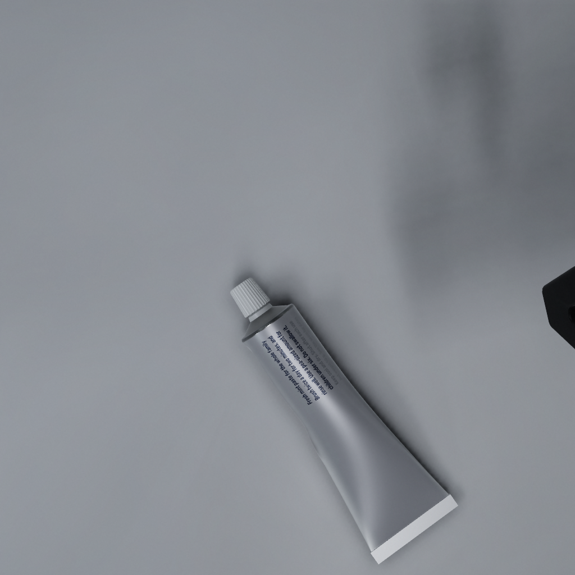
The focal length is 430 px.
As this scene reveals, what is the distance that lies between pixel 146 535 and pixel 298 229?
19.2 centimetres

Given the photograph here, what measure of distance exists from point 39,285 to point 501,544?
29.9 cm

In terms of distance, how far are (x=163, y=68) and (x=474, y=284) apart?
226 mm

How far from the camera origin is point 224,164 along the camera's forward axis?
0.254 m

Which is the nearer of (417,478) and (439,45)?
(417,478)

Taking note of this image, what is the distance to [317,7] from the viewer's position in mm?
260

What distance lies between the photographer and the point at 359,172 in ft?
0.826

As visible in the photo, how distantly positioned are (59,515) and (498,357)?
263 mm

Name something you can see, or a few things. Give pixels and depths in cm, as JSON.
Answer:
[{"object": "silver toothpaste tube", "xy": [386, 487], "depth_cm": 22.3}, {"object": "white tube cap", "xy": [252, 292], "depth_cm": 22.0}]

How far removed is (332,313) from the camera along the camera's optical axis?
9.68 inches

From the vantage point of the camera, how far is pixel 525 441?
0.238m

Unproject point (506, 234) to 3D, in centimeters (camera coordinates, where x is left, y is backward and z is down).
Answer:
(-12.7, -24.7, -3.1)

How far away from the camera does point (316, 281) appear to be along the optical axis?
247 mm

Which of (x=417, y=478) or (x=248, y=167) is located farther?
(x=248, y=167)

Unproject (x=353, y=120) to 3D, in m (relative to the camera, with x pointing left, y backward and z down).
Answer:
(-0.039, -0.254, -0.100)

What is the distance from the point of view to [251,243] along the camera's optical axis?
25.0 centimetres

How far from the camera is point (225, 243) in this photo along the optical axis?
0.250 m
